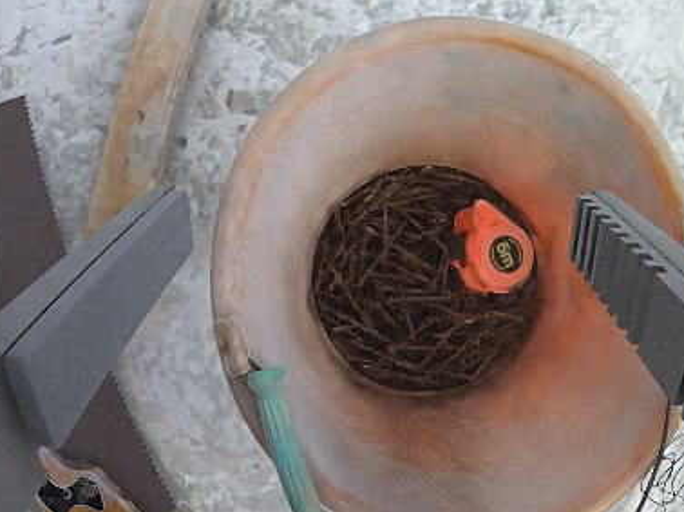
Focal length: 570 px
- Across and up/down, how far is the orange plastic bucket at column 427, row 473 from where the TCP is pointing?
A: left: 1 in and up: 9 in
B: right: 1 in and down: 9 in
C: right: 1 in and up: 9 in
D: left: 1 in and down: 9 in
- B
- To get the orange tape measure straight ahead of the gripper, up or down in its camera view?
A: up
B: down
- B
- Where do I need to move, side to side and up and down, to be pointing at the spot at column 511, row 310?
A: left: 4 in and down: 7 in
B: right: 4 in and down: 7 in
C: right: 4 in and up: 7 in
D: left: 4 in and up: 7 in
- B
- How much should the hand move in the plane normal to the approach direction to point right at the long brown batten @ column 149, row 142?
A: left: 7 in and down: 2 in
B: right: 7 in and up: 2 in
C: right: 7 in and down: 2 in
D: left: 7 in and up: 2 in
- A
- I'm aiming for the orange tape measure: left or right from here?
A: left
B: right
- B
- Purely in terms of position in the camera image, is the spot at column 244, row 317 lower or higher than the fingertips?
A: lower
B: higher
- A
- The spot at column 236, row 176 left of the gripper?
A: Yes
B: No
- A
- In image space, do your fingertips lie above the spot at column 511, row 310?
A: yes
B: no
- A
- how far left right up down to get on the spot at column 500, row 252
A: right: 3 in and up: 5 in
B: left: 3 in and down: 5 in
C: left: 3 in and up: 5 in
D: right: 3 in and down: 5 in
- D
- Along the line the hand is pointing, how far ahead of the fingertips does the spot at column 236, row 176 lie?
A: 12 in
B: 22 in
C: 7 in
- C
